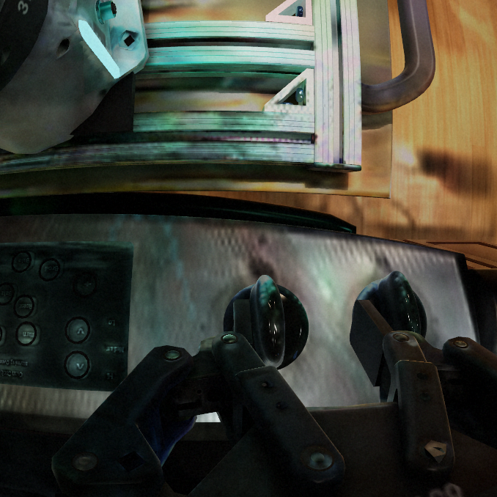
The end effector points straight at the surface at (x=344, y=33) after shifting 58 millimeters to the right and 165 millimeters up.
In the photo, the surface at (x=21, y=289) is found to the left of the gripper.
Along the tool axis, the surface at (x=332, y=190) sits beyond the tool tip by 172 millimeters.
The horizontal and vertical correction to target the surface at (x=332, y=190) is 56 millimeters to the right and 33 millimeters up.
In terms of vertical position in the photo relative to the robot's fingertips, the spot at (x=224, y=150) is further up.
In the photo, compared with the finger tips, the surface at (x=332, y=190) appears higher.
